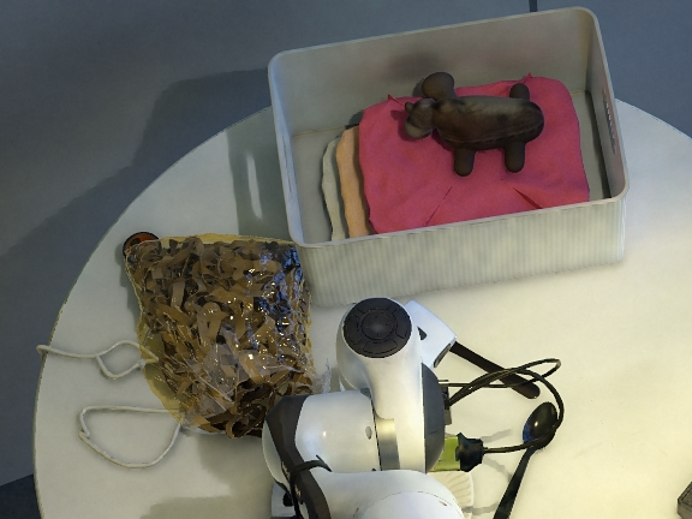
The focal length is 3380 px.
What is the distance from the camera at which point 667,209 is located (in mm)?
3908

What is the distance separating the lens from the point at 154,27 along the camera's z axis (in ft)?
13.821

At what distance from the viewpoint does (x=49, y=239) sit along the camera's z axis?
452.4 cm

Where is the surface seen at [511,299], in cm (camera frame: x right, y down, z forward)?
(18.9, 4.6, 386.6)

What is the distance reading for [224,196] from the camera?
397.1cm

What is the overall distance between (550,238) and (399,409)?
493mm

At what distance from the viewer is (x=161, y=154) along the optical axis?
14.610ft

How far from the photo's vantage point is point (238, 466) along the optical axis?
3789 millimetres

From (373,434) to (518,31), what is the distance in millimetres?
697

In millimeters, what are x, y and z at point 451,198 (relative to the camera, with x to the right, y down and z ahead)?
(120, -69, 3846)

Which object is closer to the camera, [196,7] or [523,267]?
[523,267]

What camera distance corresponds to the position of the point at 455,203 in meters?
3.841

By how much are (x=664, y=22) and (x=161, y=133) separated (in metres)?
0.731

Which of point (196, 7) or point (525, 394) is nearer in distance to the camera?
point (525, 394)

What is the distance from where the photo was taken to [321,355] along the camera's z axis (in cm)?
385.2

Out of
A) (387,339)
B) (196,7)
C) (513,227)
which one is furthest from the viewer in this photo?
(196,7)

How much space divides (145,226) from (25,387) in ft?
3.000

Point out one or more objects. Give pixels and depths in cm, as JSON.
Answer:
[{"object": "cable", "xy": [83, 425], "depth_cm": 382.3}, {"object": "black spoon", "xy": [509, 490], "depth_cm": 373.3}, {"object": "brown plush toy", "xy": [505, 126], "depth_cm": 382.7}]
